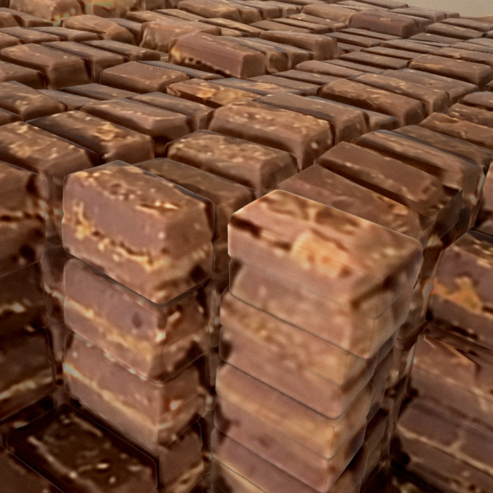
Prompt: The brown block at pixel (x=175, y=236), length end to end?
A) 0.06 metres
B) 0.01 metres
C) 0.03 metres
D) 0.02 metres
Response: A)

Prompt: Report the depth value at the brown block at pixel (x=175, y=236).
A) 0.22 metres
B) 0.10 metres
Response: A)

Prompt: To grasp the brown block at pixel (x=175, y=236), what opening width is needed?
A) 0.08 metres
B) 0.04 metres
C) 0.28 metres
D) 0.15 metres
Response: B)

